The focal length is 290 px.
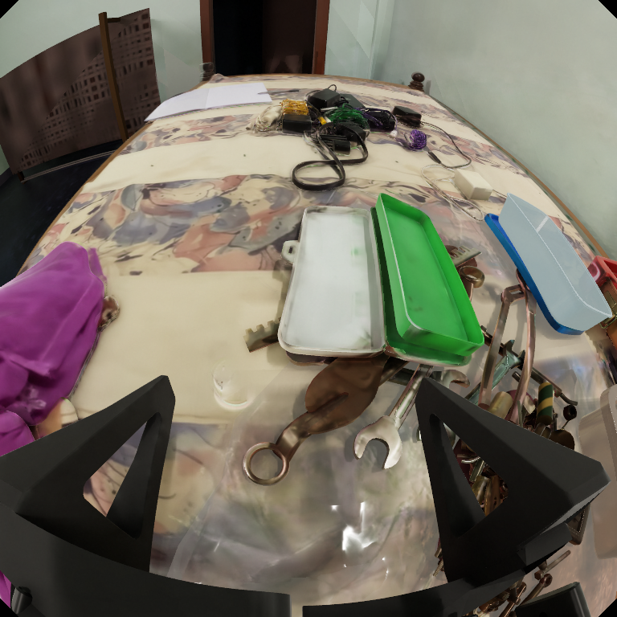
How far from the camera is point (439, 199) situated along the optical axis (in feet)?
1.299

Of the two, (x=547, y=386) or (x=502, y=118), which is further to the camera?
(x=502, y=118)

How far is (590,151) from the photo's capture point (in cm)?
39.1

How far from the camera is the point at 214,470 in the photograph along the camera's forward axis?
17.0 cm

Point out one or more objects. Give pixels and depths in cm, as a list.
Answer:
- large rusty flat wrench (361, 379): 19.1 cm
- rusty ring wrench (283, 444): 17.0 cm
- translucent plastic box (576, 287): 26.8 cm
- blue lunch box lid (497, 230): 32.4 cm
- green plastic case (418, 269): 24.6 cm

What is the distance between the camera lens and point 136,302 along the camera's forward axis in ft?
0.823

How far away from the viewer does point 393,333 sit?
201 millimetres

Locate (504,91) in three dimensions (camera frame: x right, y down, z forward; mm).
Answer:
(657, -727, 629)

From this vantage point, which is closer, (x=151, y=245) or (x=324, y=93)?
(x=151, y=245)

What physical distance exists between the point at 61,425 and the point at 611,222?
95.8 cm

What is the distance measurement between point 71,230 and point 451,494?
0.503 metres

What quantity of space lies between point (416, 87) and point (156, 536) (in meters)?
1.700

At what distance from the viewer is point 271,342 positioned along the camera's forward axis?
231mm

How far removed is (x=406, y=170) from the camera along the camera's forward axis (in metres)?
0.449

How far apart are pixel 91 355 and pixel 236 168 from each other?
1.138 ft

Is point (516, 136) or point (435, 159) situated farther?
point (516, 136)

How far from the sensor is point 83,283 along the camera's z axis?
0.221m

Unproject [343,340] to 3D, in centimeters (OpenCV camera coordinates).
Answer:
(2.6, 2.3, 21.1)
